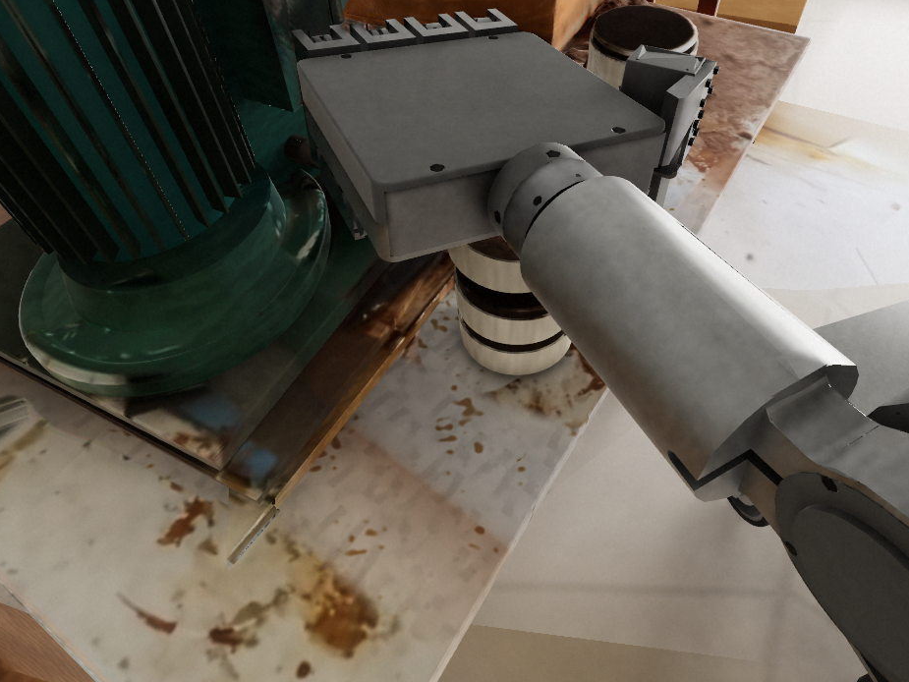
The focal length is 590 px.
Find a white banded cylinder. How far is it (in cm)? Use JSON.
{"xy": [505, 355], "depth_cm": 44.6}
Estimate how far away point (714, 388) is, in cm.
13.6
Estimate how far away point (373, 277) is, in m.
0.497
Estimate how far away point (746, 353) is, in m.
0.137
